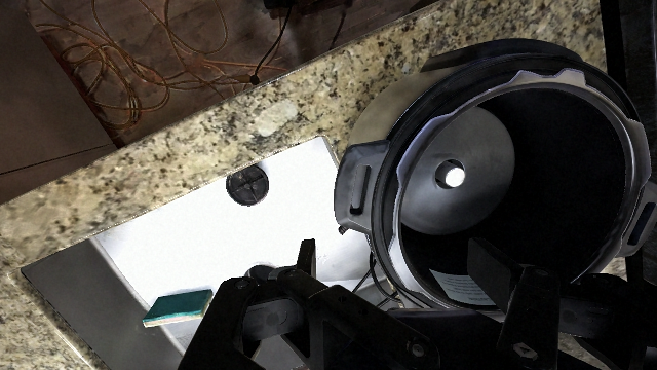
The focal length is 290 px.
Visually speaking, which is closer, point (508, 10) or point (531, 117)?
point (531, 117)

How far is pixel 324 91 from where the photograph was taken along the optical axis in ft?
1.254

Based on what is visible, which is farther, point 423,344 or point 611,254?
point 611,254

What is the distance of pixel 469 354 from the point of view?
0.249ft

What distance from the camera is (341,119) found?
15.55 inches

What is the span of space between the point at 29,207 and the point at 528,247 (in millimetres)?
635

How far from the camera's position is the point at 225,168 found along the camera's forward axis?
1.323 feet

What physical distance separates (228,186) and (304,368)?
1.209 feet

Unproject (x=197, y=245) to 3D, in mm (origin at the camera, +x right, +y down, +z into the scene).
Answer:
(-274, 126, 603)

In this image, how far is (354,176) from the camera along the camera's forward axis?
0.717 feet

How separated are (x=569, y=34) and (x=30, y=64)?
52.78 inches

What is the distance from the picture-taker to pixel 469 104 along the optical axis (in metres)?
0.200

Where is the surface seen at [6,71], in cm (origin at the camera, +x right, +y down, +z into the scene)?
(-89.1, -31.4, 79.6)

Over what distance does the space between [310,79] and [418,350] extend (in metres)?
0.358

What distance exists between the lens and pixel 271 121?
1.276 feet

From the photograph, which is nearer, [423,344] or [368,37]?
[423,344]

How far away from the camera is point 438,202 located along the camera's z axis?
0.347m

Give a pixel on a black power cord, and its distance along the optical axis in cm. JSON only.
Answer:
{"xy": [390, 298], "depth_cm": 47.2}
